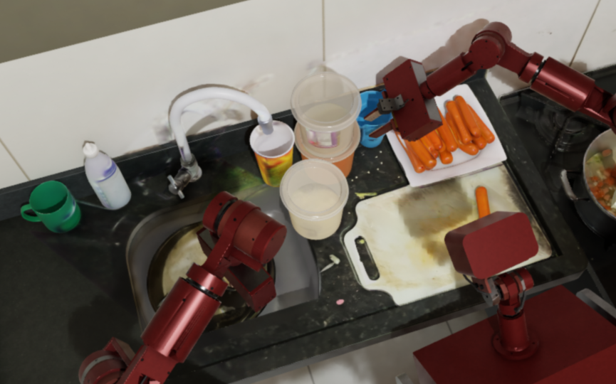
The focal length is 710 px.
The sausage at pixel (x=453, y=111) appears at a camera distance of 1.6 m.
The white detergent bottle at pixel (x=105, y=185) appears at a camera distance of 1.4 m.
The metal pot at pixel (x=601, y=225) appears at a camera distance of 1.5 m.
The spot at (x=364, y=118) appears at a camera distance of 1.5 m.
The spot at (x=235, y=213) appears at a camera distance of 0.9 m.
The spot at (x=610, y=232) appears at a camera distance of 1.5 m.
